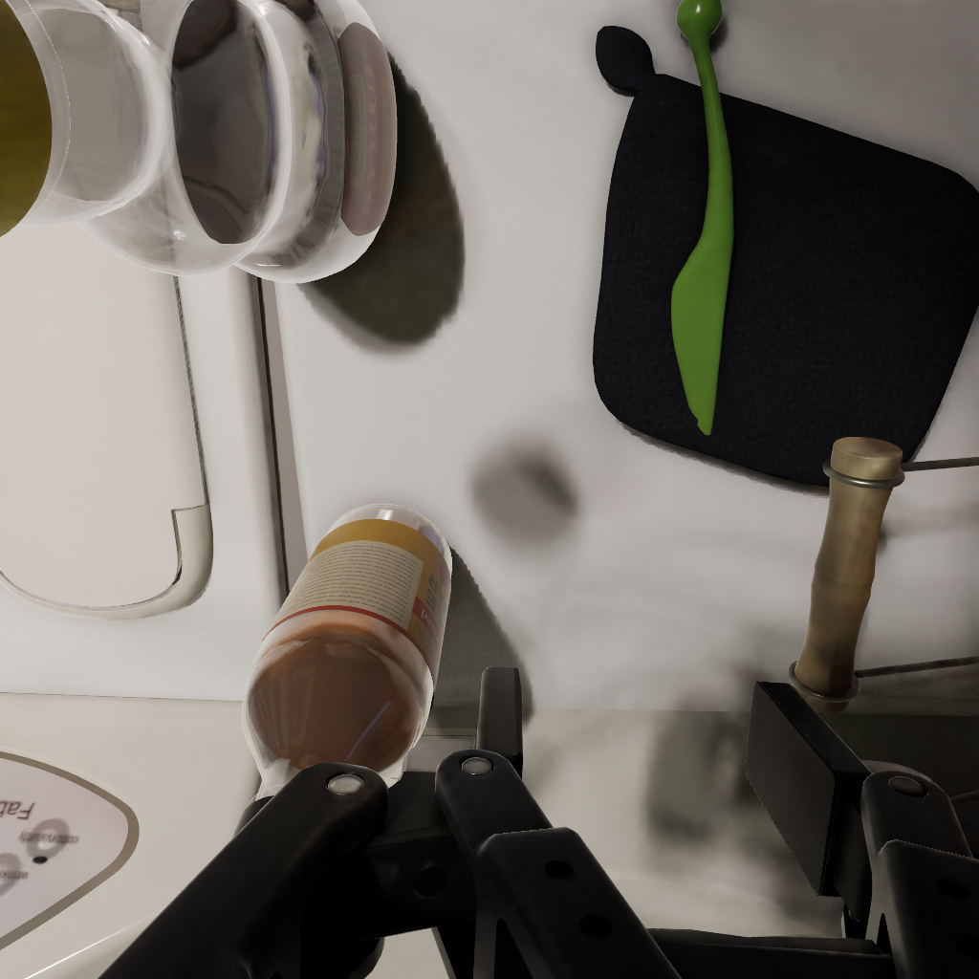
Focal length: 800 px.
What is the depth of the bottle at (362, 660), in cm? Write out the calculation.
Physical span ~ 6.3 cm
Edges: (262, 645), (437, 672)
Apparent span = sqrt((437 - 262)**2 + (672 - 645)**2) = 177 px
Distance from the camera = focal length * physical span / apparent span = 800 * 6.3 / 177 = 28.5 cm
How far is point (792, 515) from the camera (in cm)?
37.2
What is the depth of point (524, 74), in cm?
30.6
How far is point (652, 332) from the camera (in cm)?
32.7
